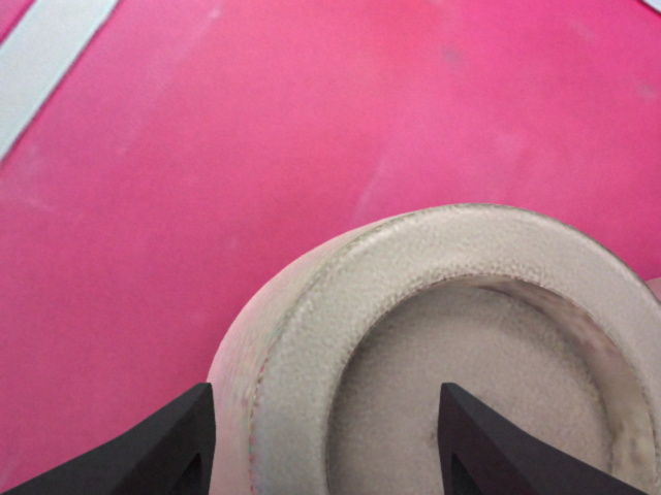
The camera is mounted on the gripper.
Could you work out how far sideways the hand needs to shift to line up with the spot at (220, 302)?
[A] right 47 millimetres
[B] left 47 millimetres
[B]
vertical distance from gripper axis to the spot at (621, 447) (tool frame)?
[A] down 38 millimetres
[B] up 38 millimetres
[A]
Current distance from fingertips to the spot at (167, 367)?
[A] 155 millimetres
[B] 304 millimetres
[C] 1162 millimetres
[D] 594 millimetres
[A]
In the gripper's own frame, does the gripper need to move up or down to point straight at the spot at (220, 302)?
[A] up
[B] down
[B]
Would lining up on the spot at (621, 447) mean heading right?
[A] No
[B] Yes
[B]
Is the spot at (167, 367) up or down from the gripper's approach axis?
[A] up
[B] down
[B]
